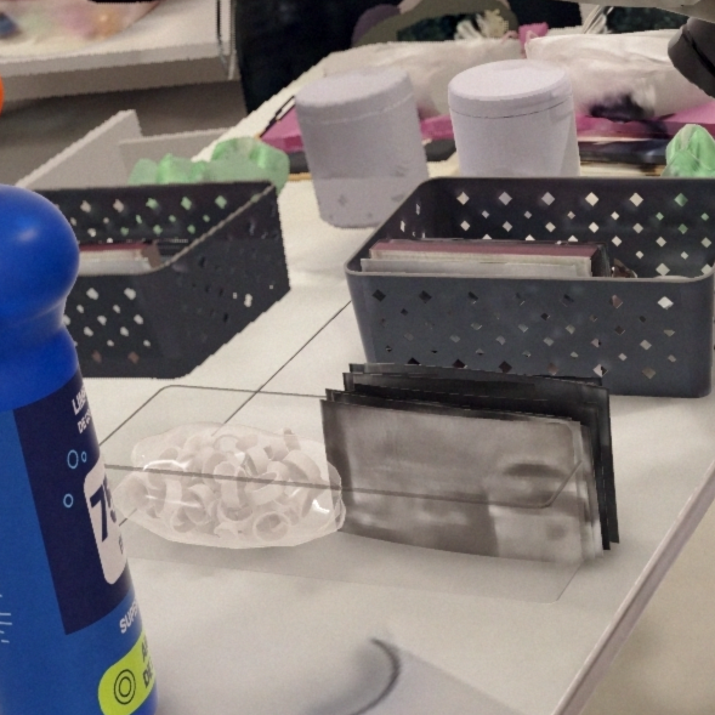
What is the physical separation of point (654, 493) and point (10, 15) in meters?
0.37

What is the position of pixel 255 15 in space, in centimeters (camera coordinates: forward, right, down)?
(123.0, -5.4, -18.2)

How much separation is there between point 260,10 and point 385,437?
0.30 metres

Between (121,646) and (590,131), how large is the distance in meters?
0.68

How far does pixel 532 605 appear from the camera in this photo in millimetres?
1002

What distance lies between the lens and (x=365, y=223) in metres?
1.35

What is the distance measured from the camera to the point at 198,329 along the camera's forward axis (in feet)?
3.88

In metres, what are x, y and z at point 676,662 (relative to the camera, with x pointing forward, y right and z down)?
(1.193, 0.165, 0.157)

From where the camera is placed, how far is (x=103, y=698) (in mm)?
920

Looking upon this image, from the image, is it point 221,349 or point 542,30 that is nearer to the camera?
point 221,349

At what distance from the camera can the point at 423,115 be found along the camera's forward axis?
142.0cm

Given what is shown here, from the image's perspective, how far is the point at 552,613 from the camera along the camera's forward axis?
99.3 cm

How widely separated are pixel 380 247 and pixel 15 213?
0.38 metres

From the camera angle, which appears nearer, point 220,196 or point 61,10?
point 61,10

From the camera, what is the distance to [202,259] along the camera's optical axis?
1185 mm

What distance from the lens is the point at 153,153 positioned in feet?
3.74
